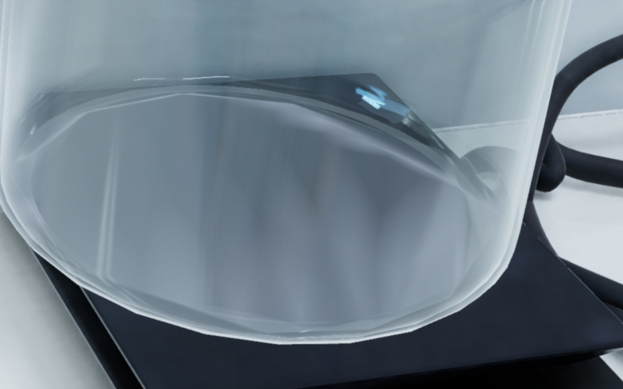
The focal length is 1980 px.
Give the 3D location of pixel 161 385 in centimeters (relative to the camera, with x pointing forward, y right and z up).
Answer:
(40.6, -3.1, -3.9)

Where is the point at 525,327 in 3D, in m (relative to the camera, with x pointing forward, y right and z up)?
(0.447, 0.048, -0.030)

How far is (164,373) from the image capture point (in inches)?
16.16

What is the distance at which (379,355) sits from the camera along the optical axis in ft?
1.41

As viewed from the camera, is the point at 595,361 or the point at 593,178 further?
the point at 593,178

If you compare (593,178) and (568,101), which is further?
(568,101)

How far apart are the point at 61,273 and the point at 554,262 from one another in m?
0.12

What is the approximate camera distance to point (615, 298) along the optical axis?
0.49m

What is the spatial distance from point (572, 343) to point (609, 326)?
13mm

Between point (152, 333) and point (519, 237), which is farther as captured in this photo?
point (519, 237)

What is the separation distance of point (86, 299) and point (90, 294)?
0.02m

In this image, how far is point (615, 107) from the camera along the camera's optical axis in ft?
1.99

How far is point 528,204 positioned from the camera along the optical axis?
534mm

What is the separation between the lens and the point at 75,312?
1.464 ft

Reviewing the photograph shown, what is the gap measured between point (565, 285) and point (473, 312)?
29 millimetres

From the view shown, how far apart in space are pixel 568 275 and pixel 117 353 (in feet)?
0.36

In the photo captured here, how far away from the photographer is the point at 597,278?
1.624 ft

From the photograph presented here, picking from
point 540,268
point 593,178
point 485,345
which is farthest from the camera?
point 593,178

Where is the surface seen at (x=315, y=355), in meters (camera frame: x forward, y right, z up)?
(0.425, 0.001, -0.034)

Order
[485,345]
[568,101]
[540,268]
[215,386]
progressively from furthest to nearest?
[568,101], [540,268], [485,345], [215,386]

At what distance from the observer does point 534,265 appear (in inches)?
18.56

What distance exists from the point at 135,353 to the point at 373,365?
51 mm

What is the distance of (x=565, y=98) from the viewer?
21.74 inches
